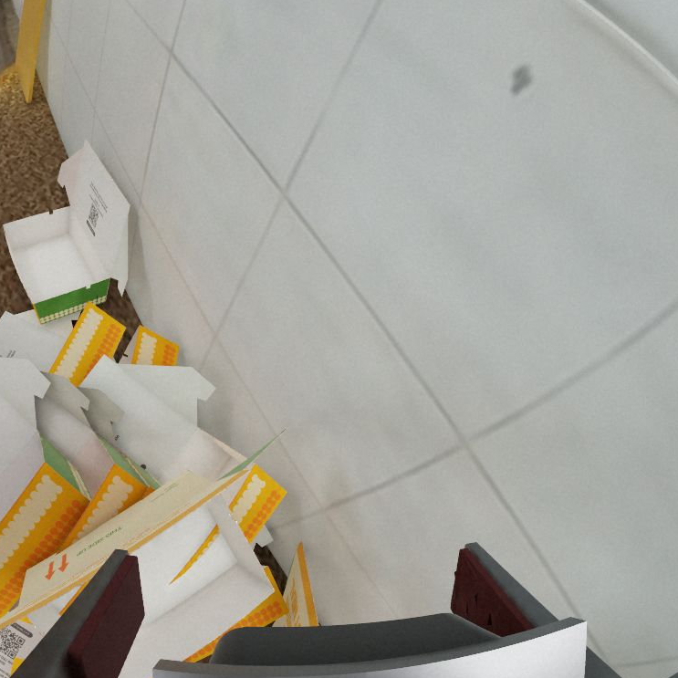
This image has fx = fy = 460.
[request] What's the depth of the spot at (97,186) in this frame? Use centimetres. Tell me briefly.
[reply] Looks like 53.1cm.
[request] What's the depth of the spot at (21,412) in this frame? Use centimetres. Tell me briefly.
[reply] Looks like 35.8cm.
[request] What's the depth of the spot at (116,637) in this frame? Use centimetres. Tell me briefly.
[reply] Looks like 8.2cm.
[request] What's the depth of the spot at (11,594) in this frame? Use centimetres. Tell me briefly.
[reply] Looks like 25.8cm.
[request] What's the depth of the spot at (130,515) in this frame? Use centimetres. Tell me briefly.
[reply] Looks like 30.0cm.
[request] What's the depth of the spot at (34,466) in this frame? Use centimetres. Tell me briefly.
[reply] Looks like 35.9cm.
